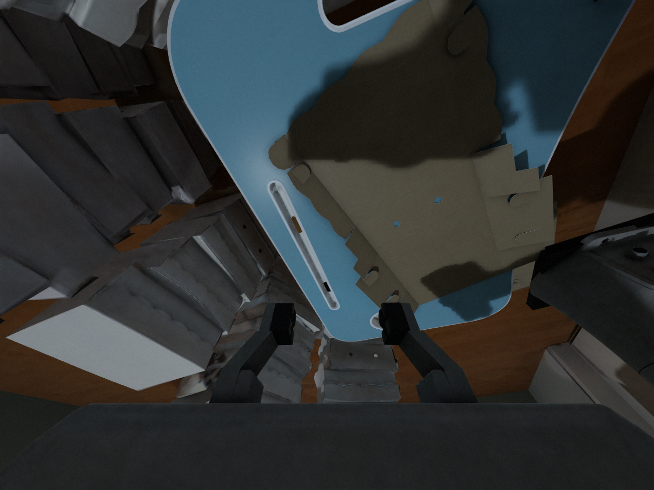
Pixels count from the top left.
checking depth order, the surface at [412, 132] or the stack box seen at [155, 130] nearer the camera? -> surface at [412, 132]
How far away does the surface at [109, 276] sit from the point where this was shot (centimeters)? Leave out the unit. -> 26.8
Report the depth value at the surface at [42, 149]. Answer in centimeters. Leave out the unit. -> 18.1
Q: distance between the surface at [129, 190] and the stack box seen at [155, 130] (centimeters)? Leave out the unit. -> 10.0
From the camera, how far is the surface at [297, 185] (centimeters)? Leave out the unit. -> 21.7
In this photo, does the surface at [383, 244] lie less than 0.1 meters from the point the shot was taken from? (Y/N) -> N.
